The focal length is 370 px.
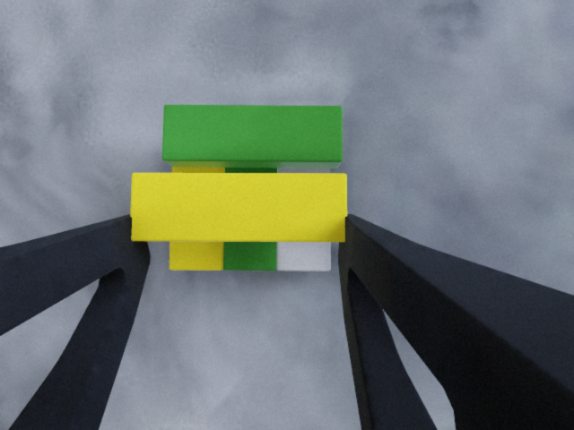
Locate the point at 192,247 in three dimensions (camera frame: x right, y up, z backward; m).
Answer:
(-0.029, -0.010, -0.112)

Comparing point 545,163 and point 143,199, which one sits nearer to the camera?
point 143,199

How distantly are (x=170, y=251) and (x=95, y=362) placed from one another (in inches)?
1.72

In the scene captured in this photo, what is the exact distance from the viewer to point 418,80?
0.147 m

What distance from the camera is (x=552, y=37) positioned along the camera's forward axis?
148mm

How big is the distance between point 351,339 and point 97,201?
0.114 meters

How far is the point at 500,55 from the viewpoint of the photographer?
148 millimetres

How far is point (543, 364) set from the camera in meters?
0.024

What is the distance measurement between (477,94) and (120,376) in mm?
178

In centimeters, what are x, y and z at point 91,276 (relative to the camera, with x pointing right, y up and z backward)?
(-3.7, -1.2, -6.9)

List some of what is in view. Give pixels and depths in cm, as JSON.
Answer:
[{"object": "yellow block", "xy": [195, 197], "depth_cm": 8.6}, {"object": "green block", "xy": [300, 133], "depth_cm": 10.3}]

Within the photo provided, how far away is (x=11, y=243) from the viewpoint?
14.3cm

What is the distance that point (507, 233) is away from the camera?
0.468 ft

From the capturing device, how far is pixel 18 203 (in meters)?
0.144

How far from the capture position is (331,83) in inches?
5.79

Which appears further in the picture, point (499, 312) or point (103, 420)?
point (103, 420)

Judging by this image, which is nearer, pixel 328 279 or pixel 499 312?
pixel 499 312
